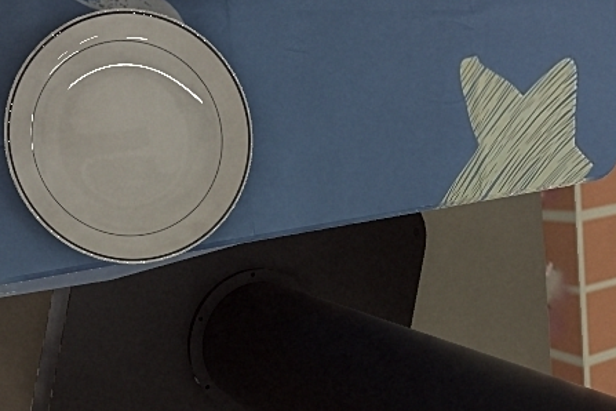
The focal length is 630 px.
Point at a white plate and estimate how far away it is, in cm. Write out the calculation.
Position in the image: (98, 94)
Edge pixels: (128, 8), (128, 263)
Size in pixels = 263 - 8 = 255 px
Actual size: about 17.2 cm
Distance from the camera = focal length * actual size / size in pixels = 630 * 17.2 / 255 = 42.5 cm
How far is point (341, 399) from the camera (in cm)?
54.5
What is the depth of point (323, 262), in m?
0.926
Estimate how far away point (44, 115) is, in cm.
42.5
